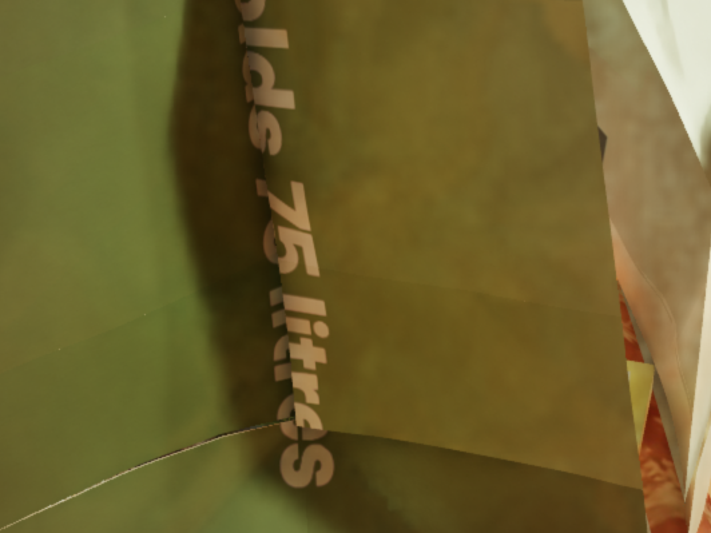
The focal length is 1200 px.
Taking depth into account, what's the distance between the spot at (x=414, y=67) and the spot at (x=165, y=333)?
142 millimeters

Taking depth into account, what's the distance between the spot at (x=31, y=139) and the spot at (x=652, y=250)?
458 millimeters

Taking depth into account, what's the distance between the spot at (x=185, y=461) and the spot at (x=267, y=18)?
187 millimeters

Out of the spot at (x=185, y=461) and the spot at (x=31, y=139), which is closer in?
The spot at (x=31, y=139)

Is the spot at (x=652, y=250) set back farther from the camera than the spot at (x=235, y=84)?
Yes

